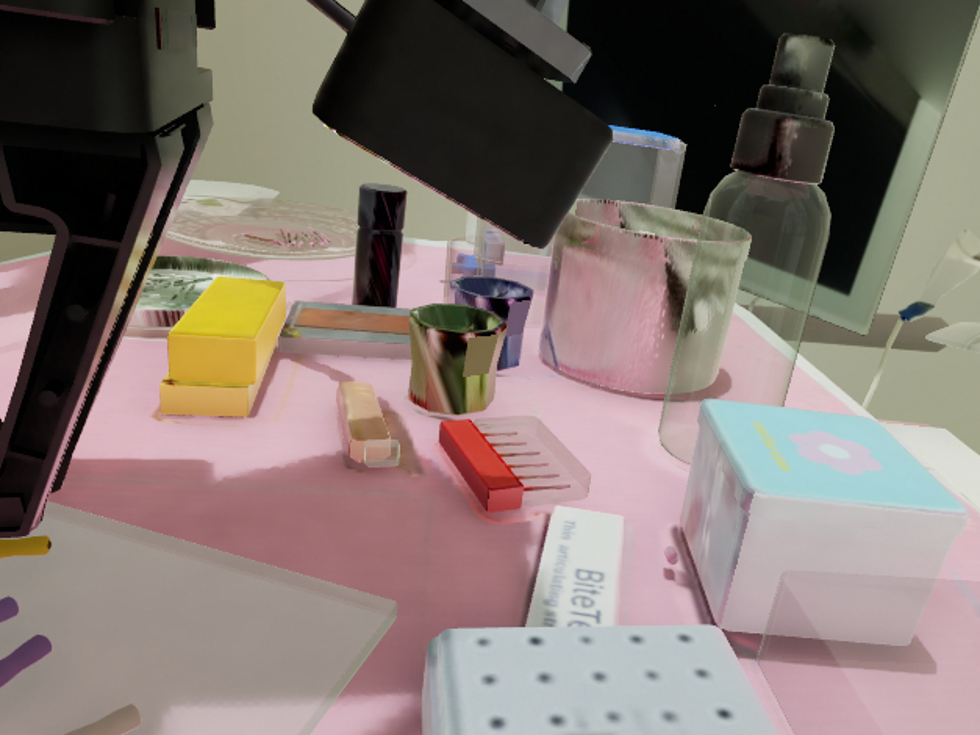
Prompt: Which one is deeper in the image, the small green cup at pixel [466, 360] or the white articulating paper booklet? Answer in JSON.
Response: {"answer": "small green cup"}

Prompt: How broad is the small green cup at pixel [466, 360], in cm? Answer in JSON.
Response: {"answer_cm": 2.7}

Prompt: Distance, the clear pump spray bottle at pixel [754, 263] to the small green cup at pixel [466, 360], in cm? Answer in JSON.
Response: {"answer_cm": 9.0}

